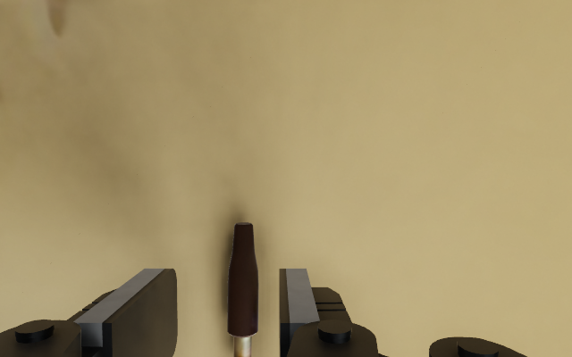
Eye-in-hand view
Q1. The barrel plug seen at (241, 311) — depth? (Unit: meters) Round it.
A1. 0.12

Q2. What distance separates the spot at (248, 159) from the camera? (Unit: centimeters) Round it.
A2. 13

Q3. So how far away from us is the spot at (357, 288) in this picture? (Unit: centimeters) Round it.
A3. 13

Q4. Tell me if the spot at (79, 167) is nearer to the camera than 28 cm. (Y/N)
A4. Y

